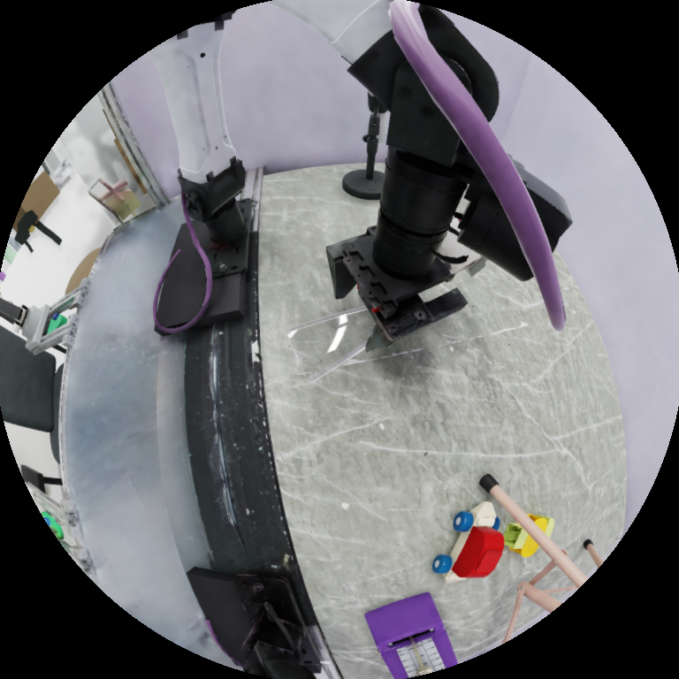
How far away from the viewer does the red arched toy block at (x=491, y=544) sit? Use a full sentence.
The distance between the lens and the red arched toy block at (x=491, y=544) is 15 cm.
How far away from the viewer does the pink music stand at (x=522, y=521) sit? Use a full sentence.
The distance between the lens and the pink music stand at (x=522, y=521) is 15 cm.
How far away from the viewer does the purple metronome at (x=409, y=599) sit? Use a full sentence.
The distance between the lens and the purple metronome at (x=409, y=599) is 16 cm.
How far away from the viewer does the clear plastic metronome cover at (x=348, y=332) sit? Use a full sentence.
The distance between the lens and the clear plastic metronome cover at (x=348, y=332) is 29 cm.
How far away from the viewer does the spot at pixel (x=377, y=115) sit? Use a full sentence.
The distance between the lens and the spot at pixel (x=377, y=115) is 29 cm.
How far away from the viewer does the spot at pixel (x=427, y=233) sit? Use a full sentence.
The distance between the lens and the spot at pixel (x=427, y=233) is 15 cm.
